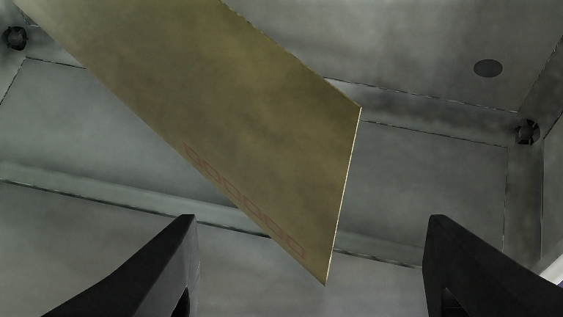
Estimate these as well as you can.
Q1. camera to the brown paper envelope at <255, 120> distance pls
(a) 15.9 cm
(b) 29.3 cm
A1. (a)

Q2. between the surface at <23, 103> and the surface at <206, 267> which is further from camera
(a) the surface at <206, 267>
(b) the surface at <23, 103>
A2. (b)

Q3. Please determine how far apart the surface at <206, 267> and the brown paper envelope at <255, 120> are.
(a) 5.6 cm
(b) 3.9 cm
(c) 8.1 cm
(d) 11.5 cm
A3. (c)

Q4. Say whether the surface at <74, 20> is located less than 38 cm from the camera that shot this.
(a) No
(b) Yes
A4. (b)

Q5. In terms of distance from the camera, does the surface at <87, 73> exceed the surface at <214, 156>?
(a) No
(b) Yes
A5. (b)

